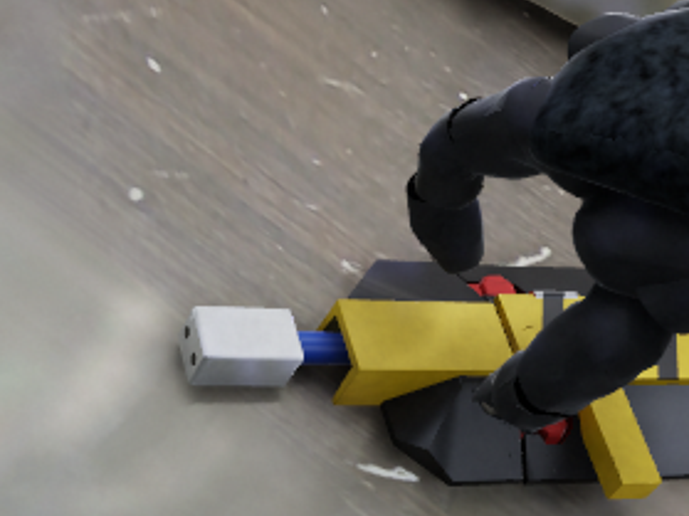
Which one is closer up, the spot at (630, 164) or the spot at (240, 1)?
spot at (630, 164)
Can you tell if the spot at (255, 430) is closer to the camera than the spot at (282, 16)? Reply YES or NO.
YES
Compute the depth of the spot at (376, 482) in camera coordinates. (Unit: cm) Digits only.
56.9
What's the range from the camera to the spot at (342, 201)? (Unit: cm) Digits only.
64.1
